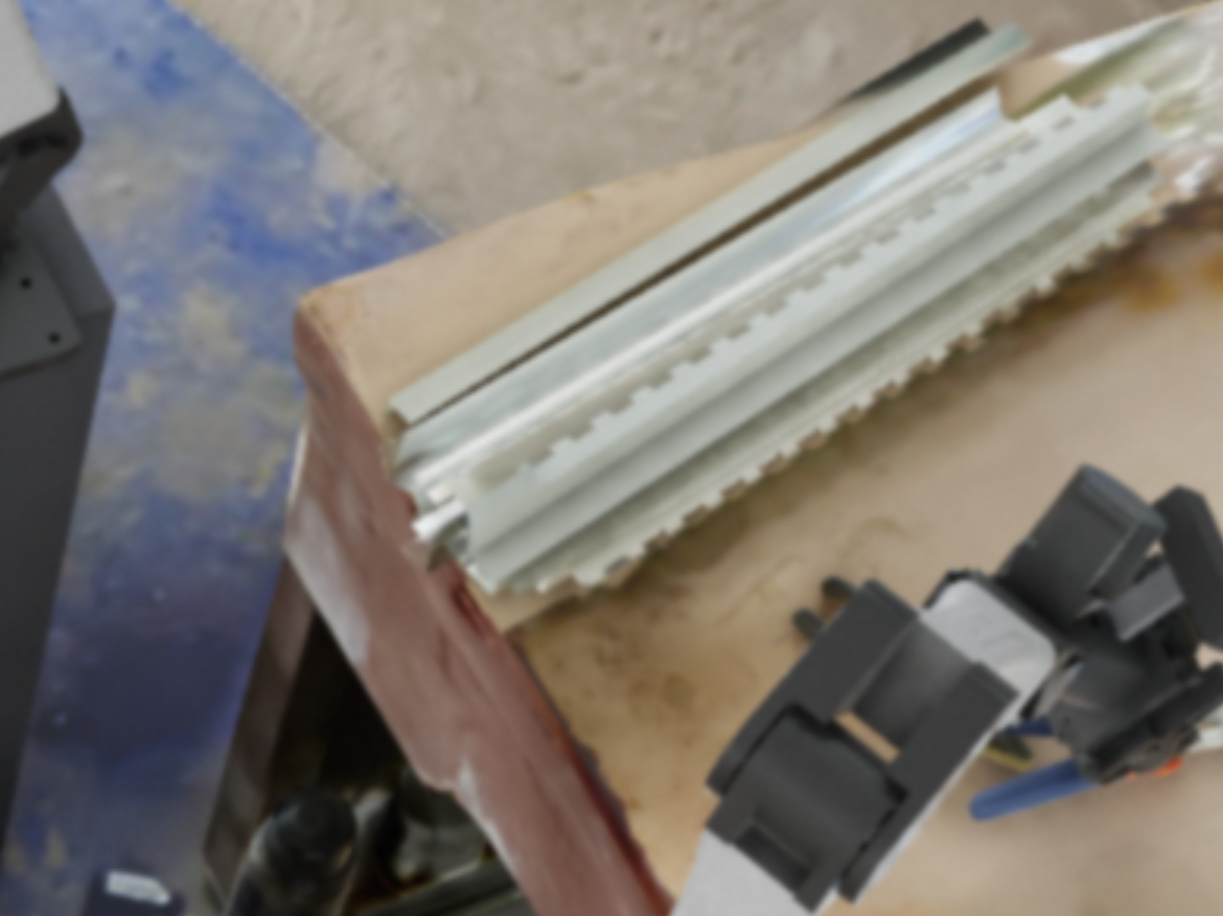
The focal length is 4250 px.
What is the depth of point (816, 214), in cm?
262.0
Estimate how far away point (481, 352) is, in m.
2.490
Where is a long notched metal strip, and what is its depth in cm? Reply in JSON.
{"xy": [826, 334], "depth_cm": 253.7}
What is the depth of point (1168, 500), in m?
2.311
